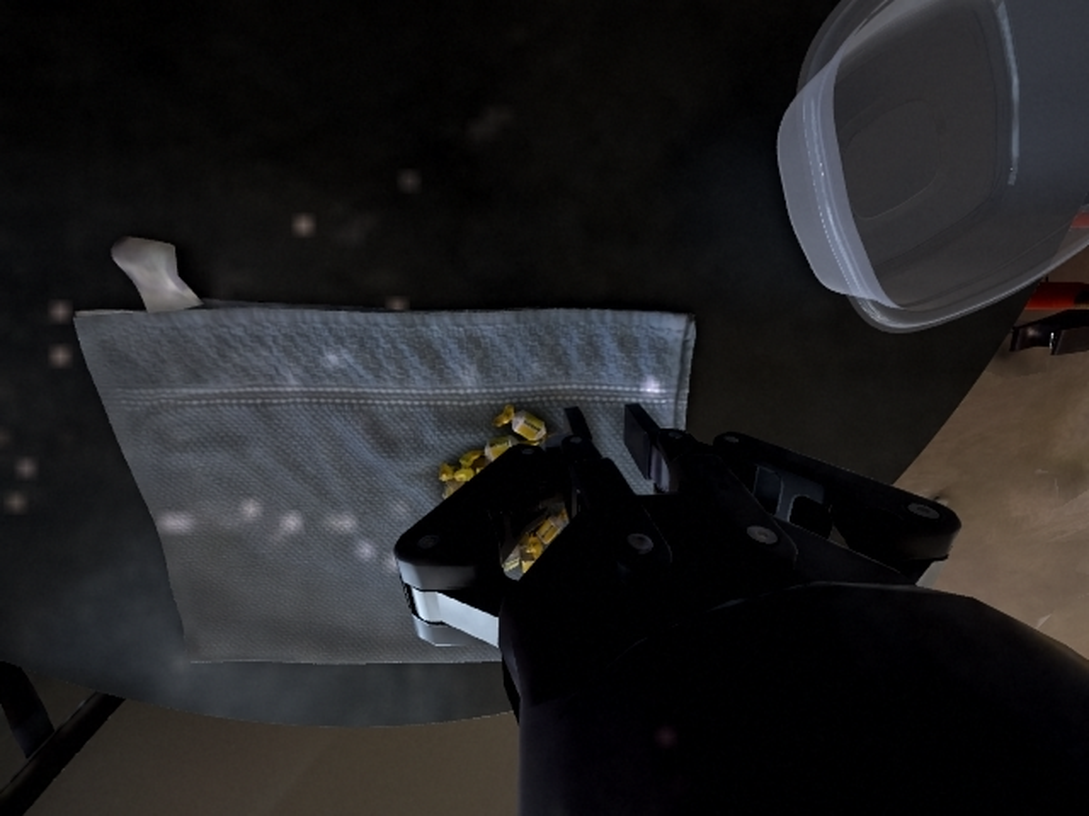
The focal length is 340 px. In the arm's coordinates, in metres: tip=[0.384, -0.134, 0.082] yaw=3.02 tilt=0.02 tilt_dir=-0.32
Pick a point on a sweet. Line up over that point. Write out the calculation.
Sweet: at (521, 420)
Going straight down, the gripper lands at: (580, 379)
Gap right in the image ≈ -0.043 m
Gap up in the image ≈ -0.024 m
Image right, in the arm's axes = (cos(yaw), sin(yaw)) = (cos(3.02), sin(3.02)) = (-0.993, 0.121)
Image up, in the arm's axes = (-sin(yaw), cos(yaw)) = (-0.121, -0.993)
Move = gap right * image right + gap up * image up = -0.043 * (-0.993, 0.121) + (-0.024) * (-0.121, -0.993) = (0.046, 0.019) m
Goal = tip + move = (0.384, -0.134) + (0.046, 0.019) = (0.430, -0.115) m
Distance to move = sqrt(0.046^2 + 0.019^2) = 0.050 m
Lined up before the move (within 0.02 m)? 0.050 >= 0.02, so no
